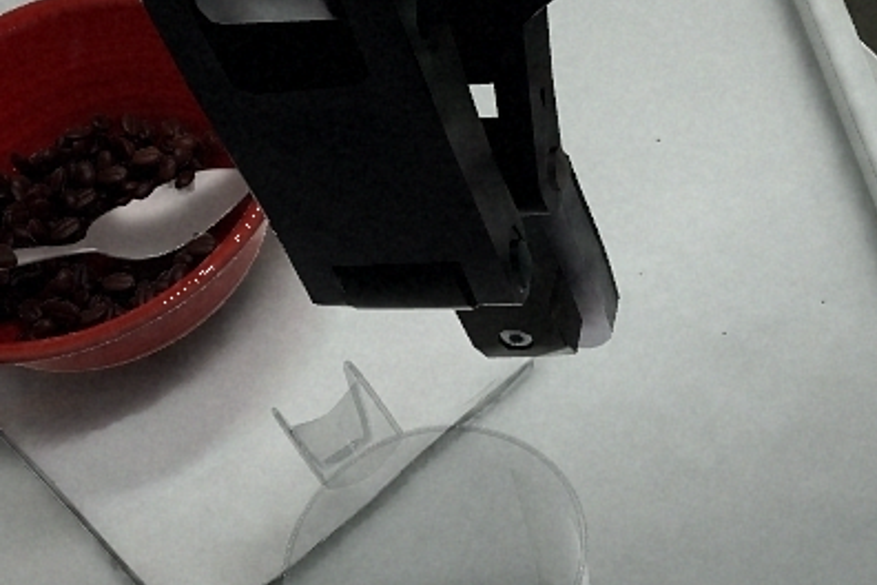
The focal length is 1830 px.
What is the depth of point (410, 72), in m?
0.17
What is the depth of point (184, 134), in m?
0.69
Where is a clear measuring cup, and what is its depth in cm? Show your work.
Pixel: (517, 519)
Endpoints: (281, 572), (586, 554)
Size in pixels = sqrt((586 - 281)**2 + (572 - 554)**2) = 306 px
Real size ~ 8.6 cm
Depth = focal length * real size / size in pixels = 1830 * 8.6 / 306 = 51.4 cm
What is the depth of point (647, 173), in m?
0.66
